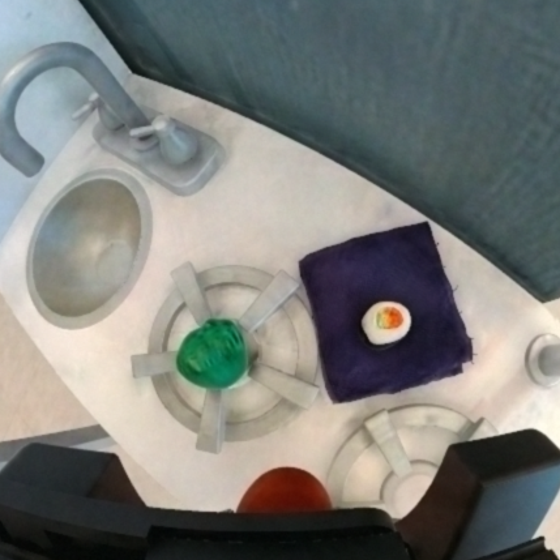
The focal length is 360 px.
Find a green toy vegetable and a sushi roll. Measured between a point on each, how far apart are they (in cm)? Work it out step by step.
Green toy vegetable: at (213, 341), depth ≈ 20.8 cm
Sushi roll: at (393, 328), depth ≈ 20.8 cm
Gap across the image ≈ 10.9 cm
Depth gap = 20.8 − 20.8 = 0.0 cm
Total distance = √(gap across the image² + depth gap²) = √(10.9² + 0.0²) = 10.9 cm
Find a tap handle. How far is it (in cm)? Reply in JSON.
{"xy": [174, 148], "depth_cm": 25.7}
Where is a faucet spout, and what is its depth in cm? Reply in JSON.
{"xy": [0, 136], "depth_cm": 16.7}
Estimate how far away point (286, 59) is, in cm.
19.7
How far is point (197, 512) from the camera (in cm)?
3.7
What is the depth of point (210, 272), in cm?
26.4
